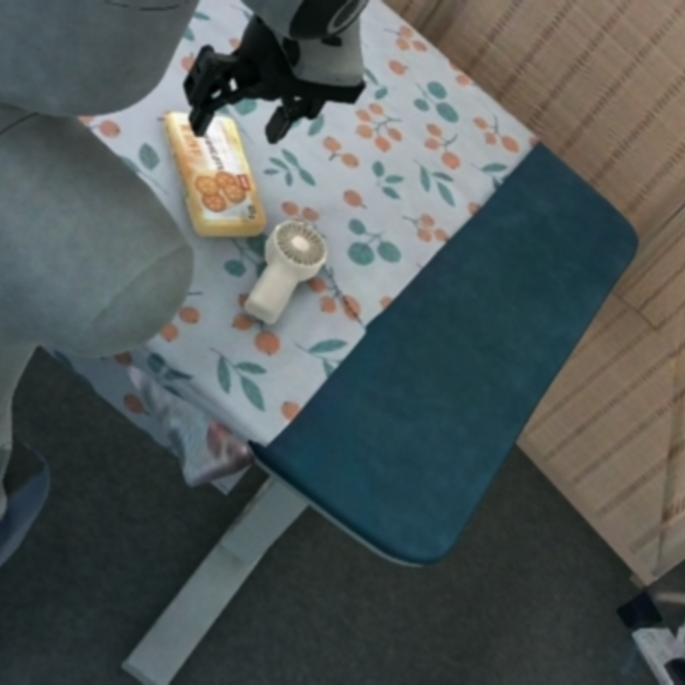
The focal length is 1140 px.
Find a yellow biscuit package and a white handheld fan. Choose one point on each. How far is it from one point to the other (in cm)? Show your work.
Yellow biscuit package: at (232, 184), depth ≈ 121.9 cm
White handheld fan: at (298, 254), depth ≈ 120.5 cm
Gap in the image plane ≈ 10.6 cm
Depth gap = 121.9 - 120.5 = 1.4 cm
Total distance = √(gap in the image plane² + depth gap²) = √(10.6² + 1.4²) = 10.7 cm
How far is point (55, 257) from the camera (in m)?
0.63
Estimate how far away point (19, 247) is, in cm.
63.3
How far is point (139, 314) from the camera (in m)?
0.66
